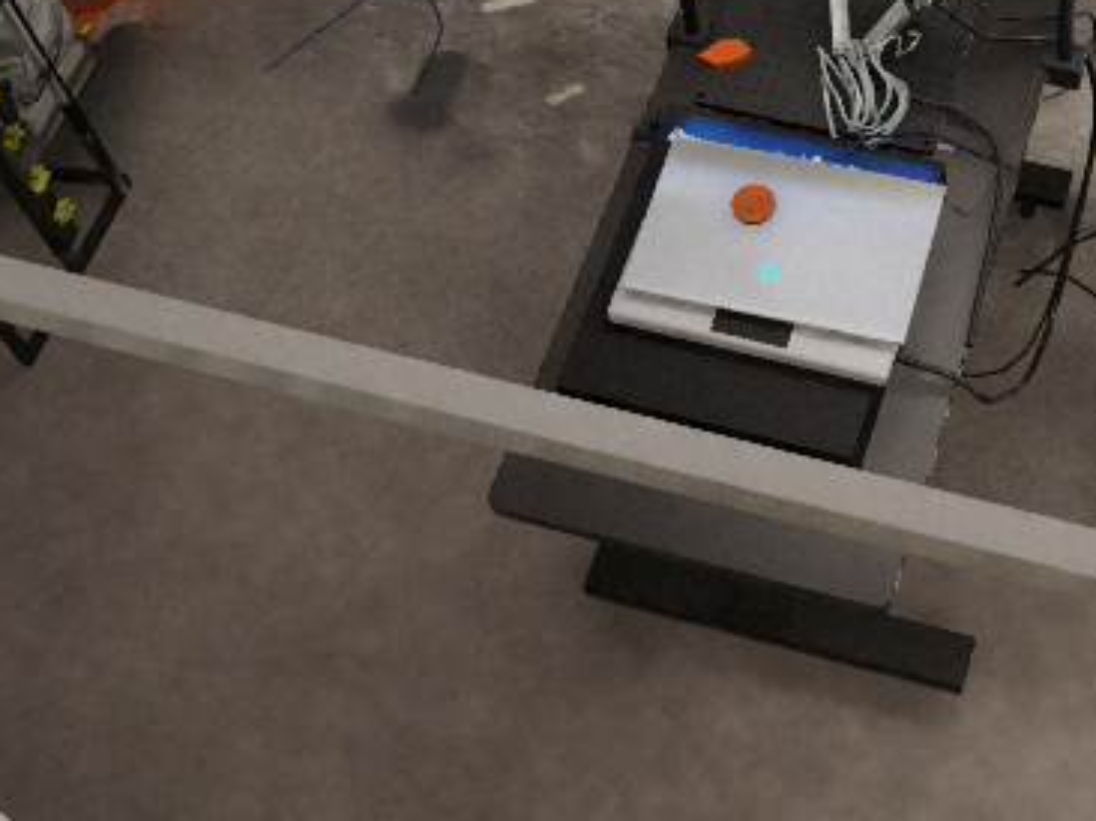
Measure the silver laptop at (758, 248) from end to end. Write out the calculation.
Actual span ≈ 39.8 cm
Opposite edges: (644, 221), (918, 287)
Span in pixels = √((918 − 644)² + (287 − 221)²) = 282 px
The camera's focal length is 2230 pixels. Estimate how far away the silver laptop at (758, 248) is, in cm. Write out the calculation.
Distance = focal length × actual span / span in pixels = 2230 × 39.8 / 282 = 314.7 cm
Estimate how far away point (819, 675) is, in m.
3.635
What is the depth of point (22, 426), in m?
3.949
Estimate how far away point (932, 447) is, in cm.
304.6
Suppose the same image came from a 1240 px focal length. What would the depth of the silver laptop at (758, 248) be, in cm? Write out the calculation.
Distance = focal length × actual span / span in pixels = 1240 × 39.8 / 282 = 175.0 cm
